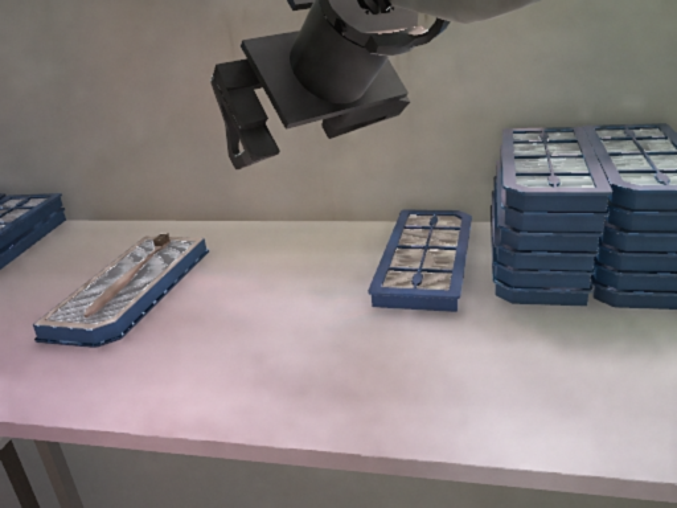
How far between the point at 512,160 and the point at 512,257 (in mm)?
104

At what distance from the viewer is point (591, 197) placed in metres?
0.495

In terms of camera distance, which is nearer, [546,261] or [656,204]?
[656,204]

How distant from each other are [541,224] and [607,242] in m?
0.064

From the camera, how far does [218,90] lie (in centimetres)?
39.6

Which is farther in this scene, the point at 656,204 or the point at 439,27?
the point at 656,204

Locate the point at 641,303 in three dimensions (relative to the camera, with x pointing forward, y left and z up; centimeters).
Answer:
(53.0, -26.9, -4.4)

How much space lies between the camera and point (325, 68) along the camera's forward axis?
0.367 meters

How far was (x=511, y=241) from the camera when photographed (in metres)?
0.536

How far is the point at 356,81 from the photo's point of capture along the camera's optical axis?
0.376 m

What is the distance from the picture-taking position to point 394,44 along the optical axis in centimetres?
33.5

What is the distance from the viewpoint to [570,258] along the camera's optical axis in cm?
52.4

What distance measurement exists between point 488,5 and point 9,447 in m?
1.214

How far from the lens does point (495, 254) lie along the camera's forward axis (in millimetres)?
570

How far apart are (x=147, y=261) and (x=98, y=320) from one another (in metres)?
0.115

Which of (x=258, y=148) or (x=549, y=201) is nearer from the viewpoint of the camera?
(x=258, y=148)

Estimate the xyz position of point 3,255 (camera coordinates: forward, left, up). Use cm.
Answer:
(73.2, 41.0, -0.2)
